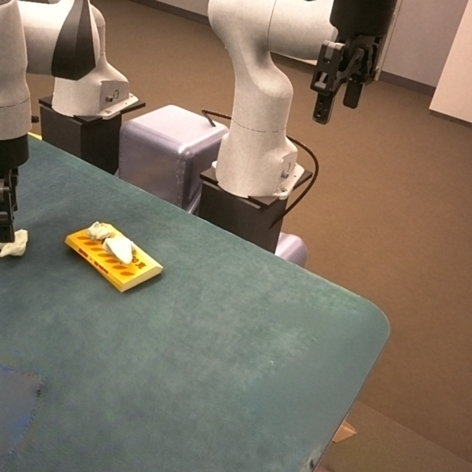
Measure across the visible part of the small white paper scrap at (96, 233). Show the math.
Actual span ~ 3.0 cm
Opposite edges: (91, 239), (104, 226)
Span in pixels = sqrt((104 - 91)**2 + (239 - 226)**2) = 18 px
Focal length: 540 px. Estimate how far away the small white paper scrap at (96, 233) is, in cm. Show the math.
Distance from the camera = focal length * actual span / span in pixels = 540 * 3.0 / 18 = 90.0 cm
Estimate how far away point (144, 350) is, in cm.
73.0
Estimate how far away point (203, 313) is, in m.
0.807
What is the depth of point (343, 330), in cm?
82.2
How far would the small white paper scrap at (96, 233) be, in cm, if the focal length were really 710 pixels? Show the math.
Distance from the camera = focal length * actual span / span in pixels = 710 * 3.0 / 18 = 118.3 cm
